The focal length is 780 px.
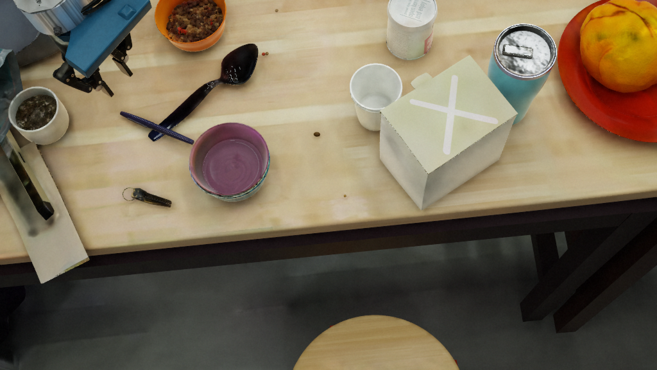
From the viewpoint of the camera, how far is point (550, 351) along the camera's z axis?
205.0 cm

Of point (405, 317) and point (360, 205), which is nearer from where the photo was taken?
point (360, 205)

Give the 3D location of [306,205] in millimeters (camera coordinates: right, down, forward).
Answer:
(-34, 32, 1203)

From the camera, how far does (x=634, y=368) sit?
6.630 ft

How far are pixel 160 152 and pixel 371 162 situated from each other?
0.34m

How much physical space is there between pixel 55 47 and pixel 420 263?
1198mm

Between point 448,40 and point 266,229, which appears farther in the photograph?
point 448,40

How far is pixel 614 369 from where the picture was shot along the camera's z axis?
6.636 ft

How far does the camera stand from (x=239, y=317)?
2134mm

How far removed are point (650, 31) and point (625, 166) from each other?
20.5cm

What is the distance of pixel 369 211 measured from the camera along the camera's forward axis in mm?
1195

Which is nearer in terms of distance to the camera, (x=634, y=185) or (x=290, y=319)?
(x=634, y=185)

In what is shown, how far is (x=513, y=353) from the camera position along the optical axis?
2053 millimetres

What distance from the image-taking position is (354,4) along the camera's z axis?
1.33 m

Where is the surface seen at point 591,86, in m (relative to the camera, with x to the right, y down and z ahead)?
(0.422, -0.158, 1.248)

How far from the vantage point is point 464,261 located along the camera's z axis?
2151 mm

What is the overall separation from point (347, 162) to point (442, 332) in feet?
3.28
